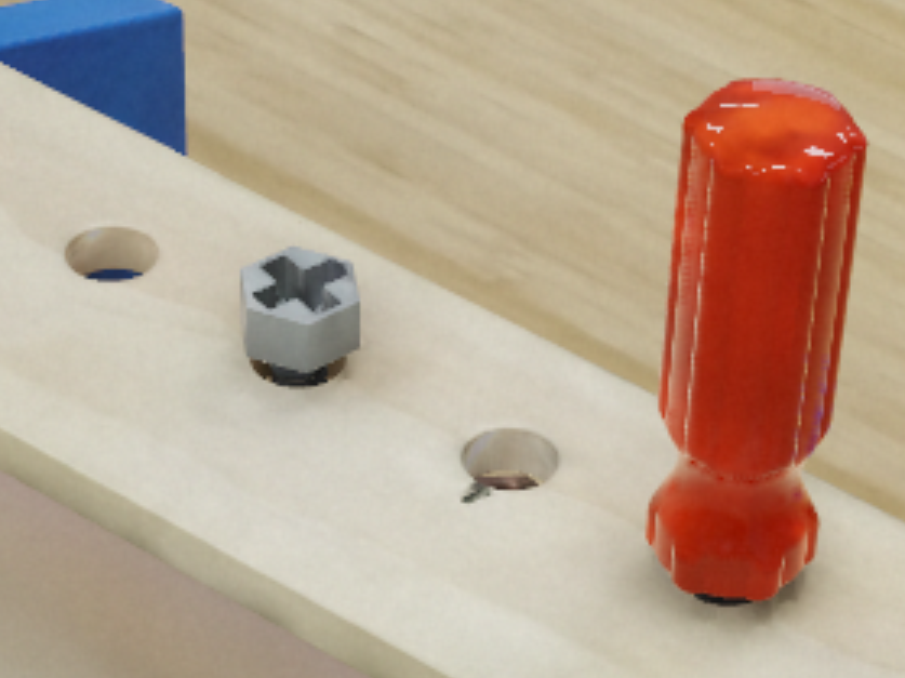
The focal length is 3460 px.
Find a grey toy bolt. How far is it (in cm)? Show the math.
Position in the image: (309, 293)
Edges: (240, 317), (360, 317)
Size in pixels = 360 - 240 = 120 px
Real size ~ 1.8 cm
Depth = focal length * real size / size in pixels = 3460 * 1.8 / 120 = 51.9 cm
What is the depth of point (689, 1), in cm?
85.2
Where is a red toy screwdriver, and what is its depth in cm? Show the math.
Position in the image: (747, 514)
Edges: (665, 333), (839, 351)
Size in pixels = sqrt((839 - 665)**2 + (351 - 333)**2) = 175 px
Real size ~ 2.5 cm
Depth = focal length * real size / size in pixels = 3460 * 2.5 / 175 = 49.4 cm
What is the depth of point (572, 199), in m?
0.783
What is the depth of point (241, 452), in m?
0.526
